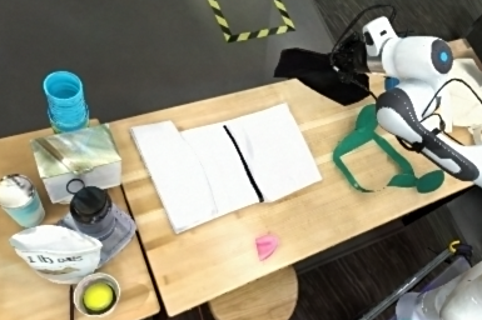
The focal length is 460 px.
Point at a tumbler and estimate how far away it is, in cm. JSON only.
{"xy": [14, 199], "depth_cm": 105.8}
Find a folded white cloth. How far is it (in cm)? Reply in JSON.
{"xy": [242, 159], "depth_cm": 144.7}
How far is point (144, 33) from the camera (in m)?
2.74
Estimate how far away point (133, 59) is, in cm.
264.3
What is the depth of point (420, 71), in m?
0.95
